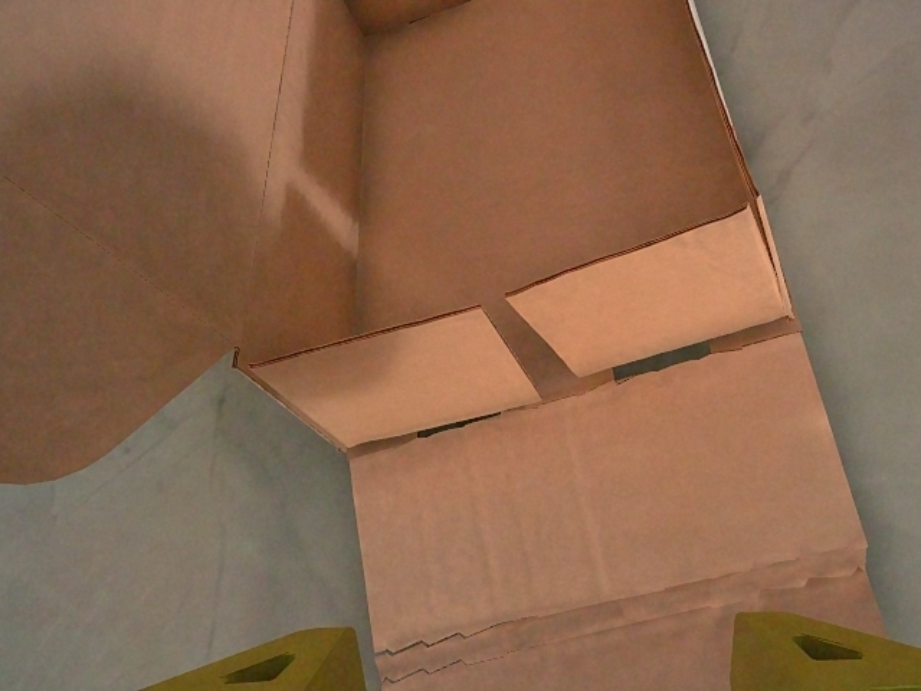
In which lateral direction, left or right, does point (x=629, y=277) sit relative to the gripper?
right
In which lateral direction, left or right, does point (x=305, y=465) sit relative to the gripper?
left
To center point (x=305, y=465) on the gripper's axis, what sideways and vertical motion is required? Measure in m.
0.059 m left / 0.039 m down
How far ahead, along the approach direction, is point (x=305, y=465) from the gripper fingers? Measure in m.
about 0.102 m
